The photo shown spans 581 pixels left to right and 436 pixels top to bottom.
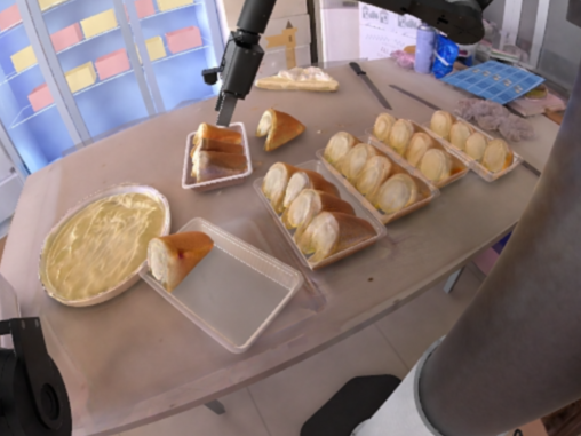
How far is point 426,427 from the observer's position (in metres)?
0.325

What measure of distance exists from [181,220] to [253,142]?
0.841 feet

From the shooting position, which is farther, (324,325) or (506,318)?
(324,325)

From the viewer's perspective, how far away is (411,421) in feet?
1.202

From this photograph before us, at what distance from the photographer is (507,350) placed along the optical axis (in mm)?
187

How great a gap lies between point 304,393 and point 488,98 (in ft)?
3.914

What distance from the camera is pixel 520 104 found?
736 mm

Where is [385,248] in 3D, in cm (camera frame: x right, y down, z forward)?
(13.9, 4.4, 45.3)

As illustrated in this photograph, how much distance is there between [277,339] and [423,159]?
39.2cm

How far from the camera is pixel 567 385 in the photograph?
14.3 cm

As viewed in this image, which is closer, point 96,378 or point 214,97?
point 96,378

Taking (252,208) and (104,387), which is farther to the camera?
(252,208)

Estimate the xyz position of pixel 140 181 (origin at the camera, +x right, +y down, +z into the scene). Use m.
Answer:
(-0.319, -0.081, 0.631)

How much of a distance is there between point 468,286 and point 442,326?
0.906ft

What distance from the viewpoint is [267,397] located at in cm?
110.9

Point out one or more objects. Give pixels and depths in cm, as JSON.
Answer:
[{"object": "blue printed sheet", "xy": [506, 80], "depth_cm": 80.4}, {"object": "cream roll", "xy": [178, 261], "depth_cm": 41.5}, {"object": "filled tray", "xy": [313, 165], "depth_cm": 56.8}]

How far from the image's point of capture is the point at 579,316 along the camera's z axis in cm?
12.3

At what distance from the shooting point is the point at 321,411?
102.0 centimetres
